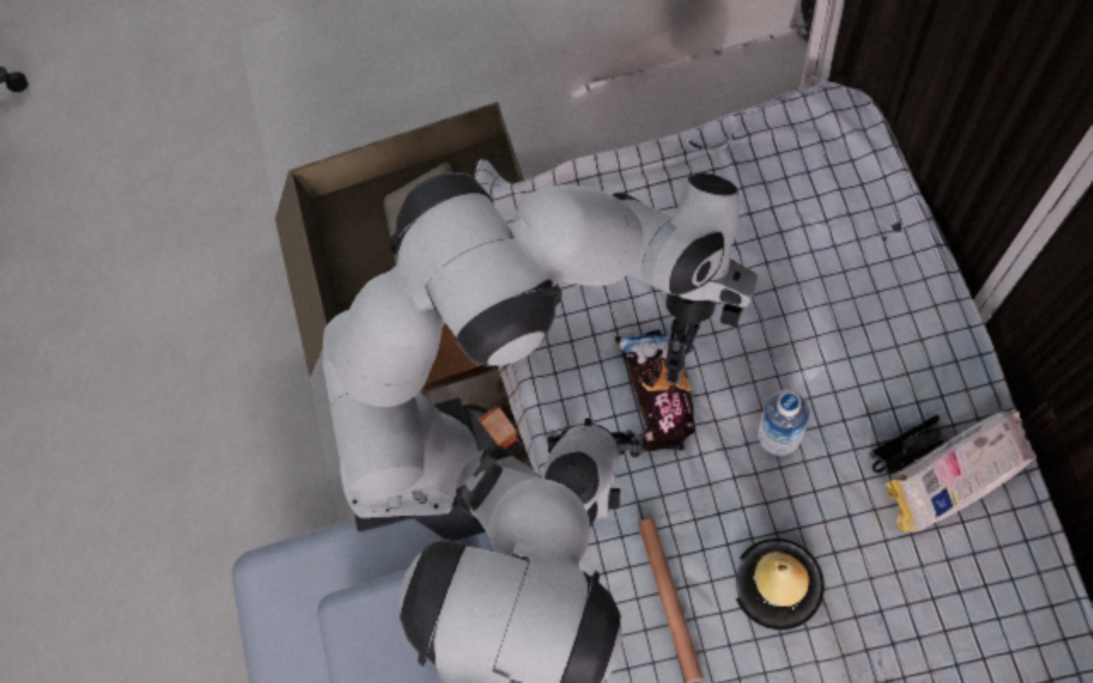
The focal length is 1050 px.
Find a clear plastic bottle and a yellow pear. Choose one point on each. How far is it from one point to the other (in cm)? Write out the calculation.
Clear plastic bottle: pixel (774, 432), depth ≈ 149.0 cm
Yellow pear: pixel (784, 588), depth ≈ 144.1 cm
Gap in the image plane ≈ 20.9 cm
Depth gap = 149.0 − 144.1 = 4.9 cm
Distance = √(gap in the image plane² + depth gap²) = √(20.9² + 4.9²) = 21.5 cm
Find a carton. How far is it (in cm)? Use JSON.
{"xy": [309, 316], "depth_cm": 221.0}
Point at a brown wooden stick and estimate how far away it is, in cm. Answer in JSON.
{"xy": [658, 557], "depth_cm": 156.3}
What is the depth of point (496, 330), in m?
1.058
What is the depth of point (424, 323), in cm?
111.0
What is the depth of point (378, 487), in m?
1.303
